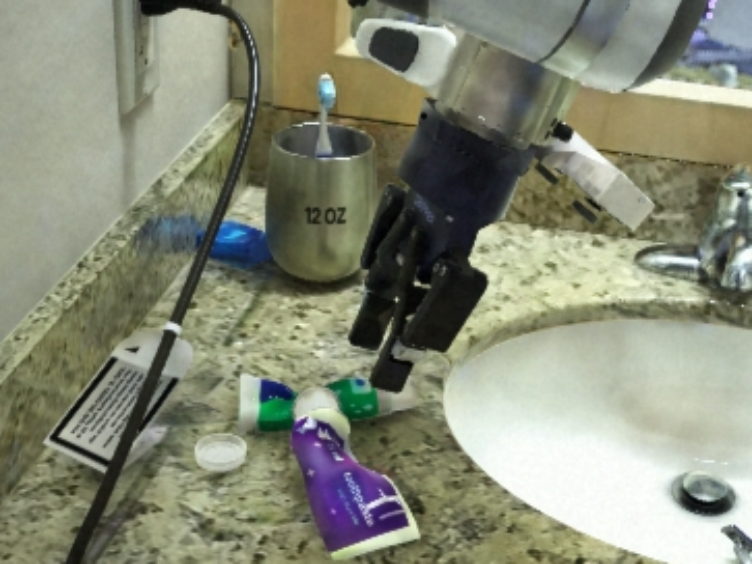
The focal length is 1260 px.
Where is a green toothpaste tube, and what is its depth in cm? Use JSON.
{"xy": [257, 395], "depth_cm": 81.7}
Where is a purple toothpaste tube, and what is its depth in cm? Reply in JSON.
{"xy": [355, 509], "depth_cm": 72.5}
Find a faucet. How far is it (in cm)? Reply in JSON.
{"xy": [724, 249], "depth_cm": 101.7}
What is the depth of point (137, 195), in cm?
92.5
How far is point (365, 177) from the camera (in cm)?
95.9
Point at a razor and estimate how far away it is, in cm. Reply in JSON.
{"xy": [742, 540], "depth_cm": 95.3}
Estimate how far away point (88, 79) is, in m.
0.806
